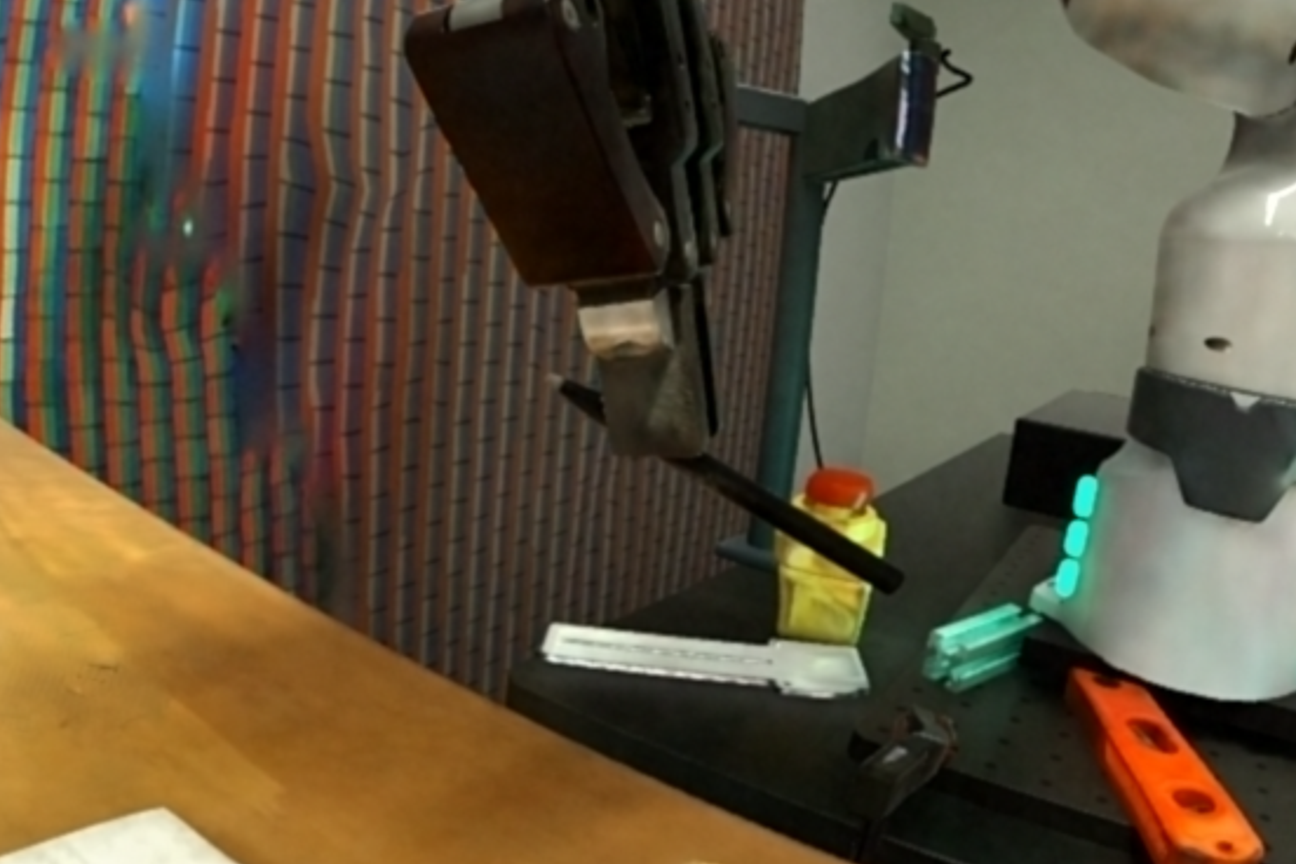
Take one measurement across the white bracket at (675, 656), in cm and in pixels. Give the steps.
True span ≈ 17.1 cm
Opposite edges: (537, 644), (866, 674)
Apparent span = √((866 − 537)² + (674 − 644)²) = 330 px
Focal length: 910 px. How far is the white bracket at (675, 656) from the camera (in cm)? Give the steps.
Distance = focal length × true span ÷ apparent span = 910 × 17.1 ÷ 330 = 47.2 cm
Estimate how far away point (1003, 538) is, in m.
0.716
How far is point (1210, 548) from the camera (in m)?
0.342
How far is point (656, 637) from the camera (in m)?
0.477
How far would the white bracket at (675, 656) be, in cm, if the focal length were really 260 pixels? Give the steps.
Distance = focal length × true span ÷ apparent span = 260 × 17.1 ÷ 330 = 13.5 cm
